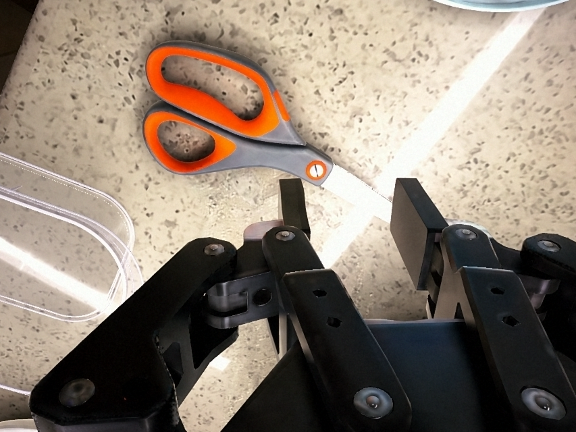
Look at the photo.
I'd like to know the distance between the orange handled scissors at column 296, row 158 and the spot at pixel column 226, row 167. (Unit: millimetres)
40 mm.
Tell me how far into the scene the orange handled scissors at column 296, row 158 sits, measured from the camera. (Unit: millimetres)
266 mm.
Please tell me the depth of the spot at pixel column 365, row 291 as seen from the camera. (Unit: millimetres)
321 mm.
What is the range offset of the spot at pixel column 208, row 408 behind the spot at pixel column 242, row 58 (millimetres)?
119 mm.
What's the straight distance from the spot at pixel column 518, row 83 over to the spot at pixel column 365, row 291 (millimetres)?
155 mm.
